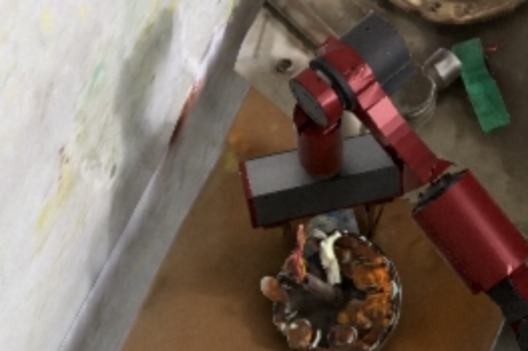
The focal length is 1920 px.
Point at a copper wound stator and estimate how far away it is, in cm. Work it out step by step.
Position in the image: (314, 301)
Edge pixels: (297, 350), (372, 240)
Size in pixels = √((372 − 297)² + (350 − 240)²) = 133 px
Physical size ≈ 13.4 cm
Depth = focal length × physical size ÷ size in pixels = 1920 × 13.4 ÷ 133 = 193.4 cm
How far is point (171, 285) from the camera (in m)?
2.018
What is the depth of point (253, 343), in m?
1.978
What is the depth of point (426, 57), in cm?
213.2
